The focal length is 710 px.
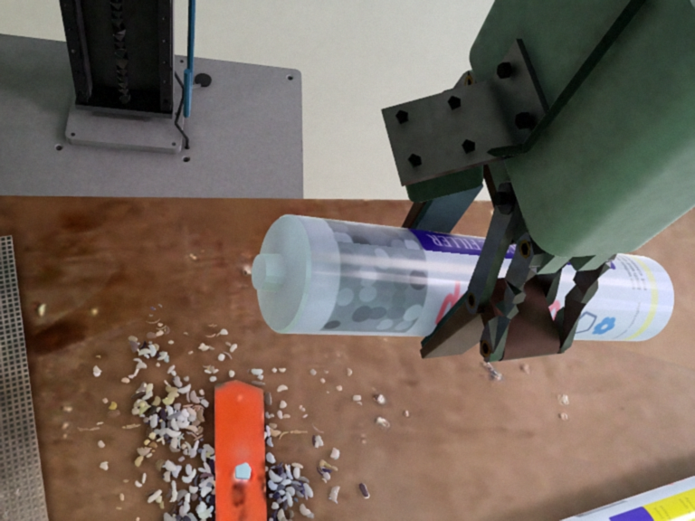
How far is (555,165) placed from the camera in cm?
19.0

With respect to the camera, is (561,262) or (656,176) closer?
(656,176)

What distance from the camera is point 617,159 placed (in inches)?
6.60

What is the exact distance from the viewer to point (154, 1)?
3.058 feet

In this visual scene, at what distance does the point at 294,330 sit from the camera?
0.271 m

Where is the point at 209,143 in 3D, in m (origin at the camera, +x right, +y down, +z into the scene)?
(-0.220, -0.187, 1.125)

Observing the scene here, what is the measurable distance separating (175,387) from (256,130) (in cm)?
72.8

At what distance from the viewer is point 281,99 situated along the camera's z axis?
120.1 cm

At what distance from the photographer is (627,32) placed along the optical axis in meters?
0.159

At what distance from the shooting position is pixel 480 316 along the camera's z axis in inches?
10.12

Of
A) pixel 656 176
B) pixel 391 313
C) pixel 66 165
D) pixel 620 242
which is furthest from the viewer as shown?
pixel 66 165

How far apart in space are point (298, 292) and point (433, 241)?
6.8 cm

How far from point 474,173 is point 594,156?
0.142ft

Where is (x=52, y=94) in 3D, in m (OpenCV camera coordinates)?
(-0.463, -0.260, 1.106)

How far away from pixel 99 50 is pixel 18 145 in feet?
0.632

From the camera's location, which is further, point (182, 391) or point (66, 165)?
point (66, 165)

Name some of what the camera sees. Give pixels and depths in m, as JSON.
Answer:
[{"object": "flat orange strip", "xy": [231, 478], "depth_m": 0.467}, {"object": "sealant tube", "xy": [414, 271], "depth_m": 0.283}]

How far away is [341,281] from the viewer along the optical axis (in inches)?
10.44
